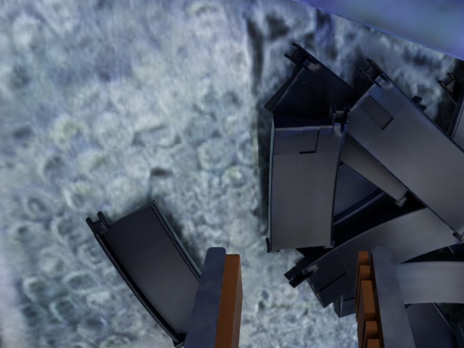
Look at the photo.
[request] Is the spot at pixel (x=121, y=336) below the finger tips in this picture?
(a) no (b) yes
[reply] b
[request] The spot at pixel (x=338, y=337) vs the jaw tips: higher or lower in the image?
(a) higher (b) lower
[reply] b
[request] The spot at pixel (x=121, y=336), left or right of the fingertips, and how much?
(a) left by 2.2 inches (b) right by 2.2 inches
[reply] a
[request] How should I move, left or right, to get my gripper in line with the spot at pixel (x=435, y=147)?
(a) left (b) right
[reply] b
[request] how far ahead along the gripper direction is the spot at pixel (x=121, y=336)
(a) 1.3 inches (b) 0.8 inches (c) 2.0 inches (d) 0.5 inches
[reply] a
